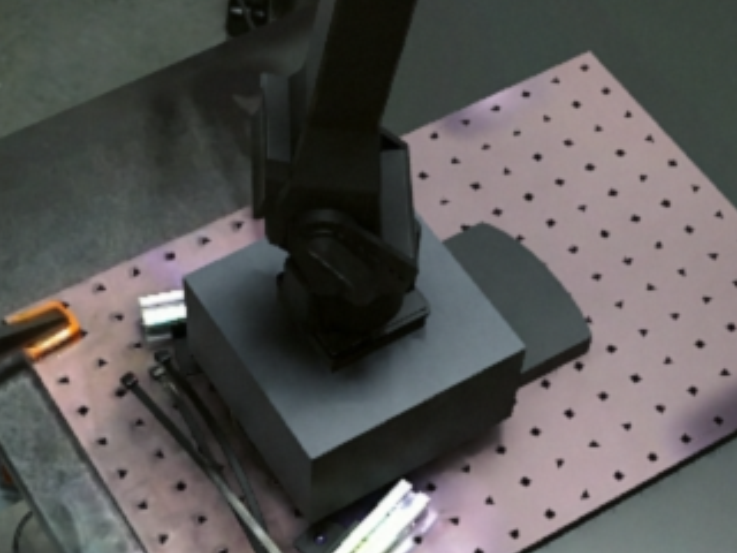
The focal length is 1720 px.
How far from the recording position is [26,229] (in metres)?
1.124

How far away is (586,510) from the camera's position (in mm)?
1002

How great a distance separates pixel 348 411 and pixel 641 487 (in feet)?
0.671

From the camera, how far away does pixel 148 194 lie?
114.5 centimetres

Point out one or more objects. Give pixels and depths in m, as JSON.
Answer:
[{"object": "aluminium profile", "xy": [408, 510], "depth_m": 0.974}]

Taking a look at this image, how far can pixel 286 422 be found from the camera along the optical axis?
0.920 metres

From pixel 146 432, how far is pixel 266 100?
0.271 metres

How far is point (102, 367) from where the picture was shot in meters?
1.048

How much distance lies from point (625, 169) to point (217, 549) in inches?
15.34

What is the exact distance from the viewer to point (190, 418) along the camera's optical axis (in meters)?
1.024

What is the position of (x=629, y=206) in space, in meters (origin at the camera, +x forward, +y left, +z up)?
(1.140, -0.173, 0.046)

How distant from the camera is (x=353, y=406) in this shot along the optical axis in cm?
92.8

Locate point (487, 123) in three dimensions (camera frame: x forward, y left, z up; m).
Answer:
(1.178, -0.081, 0.104)

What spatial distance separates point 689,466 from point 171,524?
31.4 cm

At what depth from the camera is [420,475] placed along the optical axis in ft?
3.319
